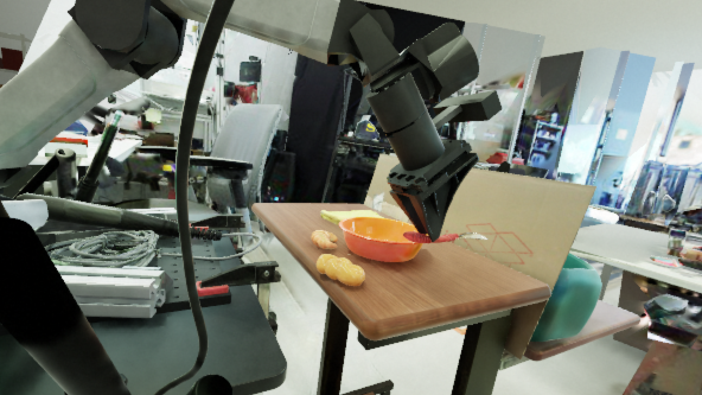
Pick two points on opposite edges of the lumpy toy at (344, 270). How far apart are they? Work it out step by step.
Actual span ≈ 7.5 cm
Edge pixels: (317, 259), (365, 279)
Apparent span = √((365 − 317)² + (279 − 259)²) = 52 px
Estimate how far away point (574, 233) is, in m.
0.505
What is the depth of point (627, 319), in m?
0.728
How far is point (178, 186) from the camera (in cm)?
12.0
